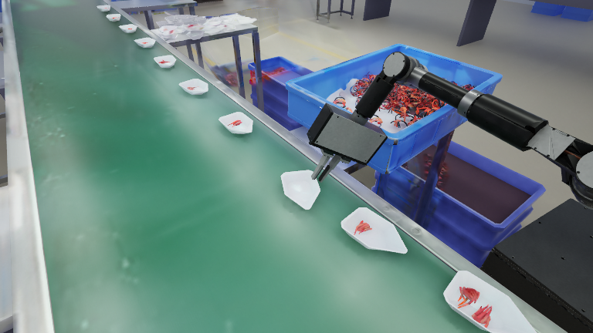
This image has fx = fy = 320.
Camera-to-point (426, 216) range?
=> 1.467 m
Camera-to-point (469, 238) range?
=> 1.306 m
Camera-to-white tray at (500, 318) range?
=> 0.516 m
